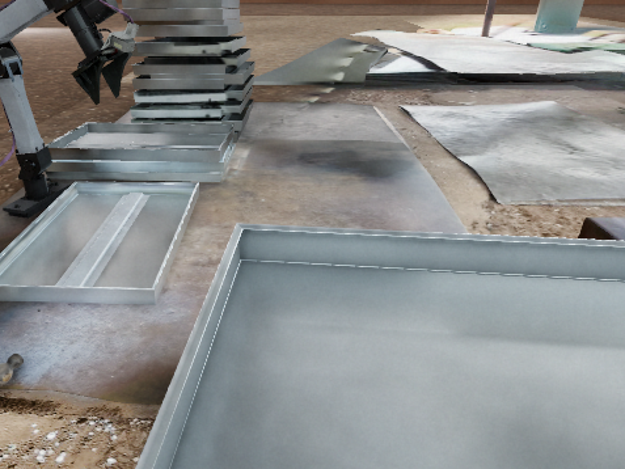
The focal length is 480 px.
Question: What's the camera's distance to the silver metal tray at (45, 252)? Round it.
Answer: Approximately 112cm.

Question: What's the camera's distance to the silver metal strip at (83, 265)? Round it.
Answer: Approximately 106cm.

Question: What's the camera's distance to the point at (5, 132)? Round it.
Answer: Approximately 220cm.

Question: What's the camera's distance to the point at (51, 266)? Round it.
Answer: Approximately 106cm.

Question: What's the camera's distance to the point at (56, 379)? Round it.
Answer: Approximately 75cm.

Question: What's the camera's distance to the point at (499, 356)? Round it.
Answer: Approximately 37cm.

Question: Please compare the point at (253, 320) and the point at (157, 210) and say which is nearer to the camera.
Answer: Going with the point at (253, 320).

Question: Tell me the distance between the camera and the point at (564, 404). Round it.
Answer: About 33cm from the camera.

